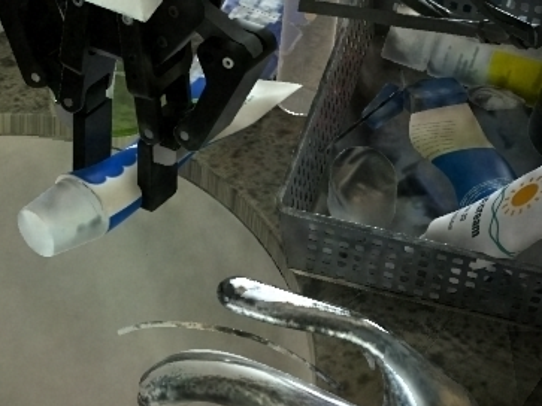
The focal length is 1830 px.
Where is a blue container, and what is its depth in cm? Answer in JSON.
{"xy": [430, 99], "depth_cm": 100.8}
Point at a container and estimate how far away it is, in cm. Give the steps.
Location: (351, 190)
Opposite edges: (328, 183), (396, 190)
Apparent size = √((396 − 328)² + (190 − 183)²) = 68 px
Physical size ≈ 3.6 cm
Depth = focal length × physical size / apparent size = 1830 × 3.6 / 68 = 96.9 cm
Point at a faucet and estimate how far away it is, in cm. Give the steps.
Location: (176, 382)
Opposite edges: (140, 378), (346, 400)
Apparent size = √((346 − 140)² + (400 − 378)²) = 207 px
Physical size ≈ 9.2 cm
Depth = focal length × physical size / apparent size = 1830 × 9.2 / 207 = 81.3 cm
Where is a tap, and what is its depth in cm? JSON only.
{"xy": [406, 391], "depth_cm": 76.0}
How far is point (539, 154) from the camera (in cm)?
100.4
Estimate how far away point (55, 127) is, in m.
1.046
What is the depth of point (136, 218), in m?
1.052
